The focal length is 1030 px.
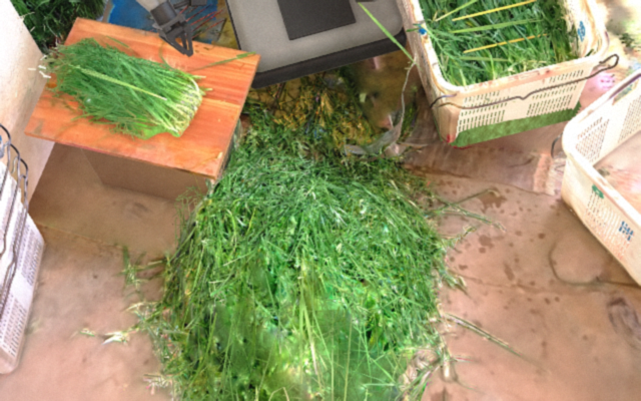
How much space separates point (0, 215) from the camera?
2534 millimetres

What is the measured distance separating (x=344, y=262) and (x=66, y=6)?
114.3 centimetres

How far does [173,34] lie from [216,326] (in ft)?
2.49

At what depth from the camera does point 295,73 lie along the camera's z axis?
9.954ft

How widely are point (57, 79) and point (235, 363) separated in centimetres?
92.3

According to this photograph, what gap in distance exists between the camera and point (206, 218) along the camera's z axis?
9.129 ft

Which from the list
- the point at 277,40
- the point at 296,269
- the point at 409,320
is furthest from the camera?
the point at 277,40

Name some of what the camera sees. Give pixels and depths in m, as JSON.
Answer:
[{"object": "translucent twisted strip", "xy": [383, 139], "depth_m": 2.967}, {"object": "white plastic crate", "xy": [597, 34], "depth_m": 2.721}, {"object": "green plant stalk", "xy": [95, 74], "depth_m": 2.748}]

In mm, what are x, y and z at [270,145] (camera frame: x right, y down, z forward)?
(-143, -158, 2982)

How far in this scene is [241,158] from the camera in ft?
9.76

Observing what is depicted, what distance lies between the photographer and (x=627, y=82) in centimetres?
263.4

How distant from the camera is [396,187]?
2857 mm

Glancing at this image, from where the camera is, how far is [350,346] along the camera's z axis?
2.60m

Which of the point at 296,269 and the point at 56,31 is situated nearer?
the point at 296,269

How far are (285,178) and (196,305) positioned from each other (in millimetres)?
455

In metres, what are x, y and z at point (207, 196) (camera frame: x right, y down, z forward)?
(-0.310, -0.010, 2.843)

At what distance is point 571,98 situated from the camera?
289.0 centimetres

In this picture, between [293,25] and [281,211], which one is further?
[293,25]
